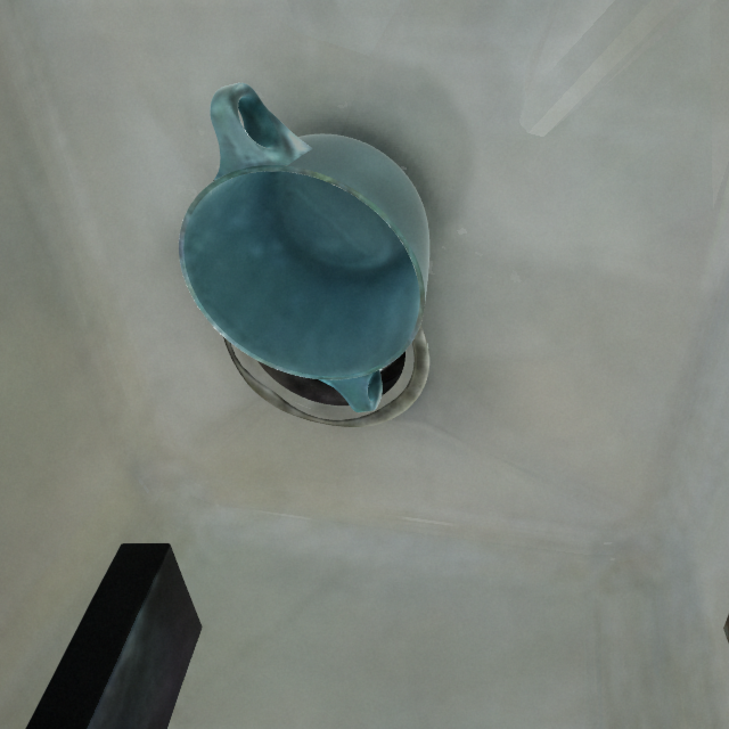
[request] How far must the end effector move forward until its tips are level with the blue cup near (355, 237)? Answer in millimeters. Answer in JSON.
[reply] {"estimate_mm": 216}
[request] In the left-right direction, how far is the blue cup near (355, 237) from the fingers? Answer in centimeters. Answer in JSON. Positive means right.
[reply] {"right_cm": -5.1}
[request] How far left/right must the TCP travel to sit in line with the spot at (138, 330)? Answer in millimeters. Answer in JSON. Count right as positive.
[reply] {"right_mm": -178}
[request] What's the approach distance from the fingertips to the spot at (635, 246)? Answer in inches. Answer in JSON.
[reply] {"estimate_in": 7.8}
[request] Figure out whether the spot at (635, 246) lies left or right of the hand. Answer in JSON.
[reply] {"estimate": "right"}
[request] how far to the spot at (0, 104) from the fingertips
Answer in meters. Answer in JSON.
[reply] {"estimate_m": 0.294}
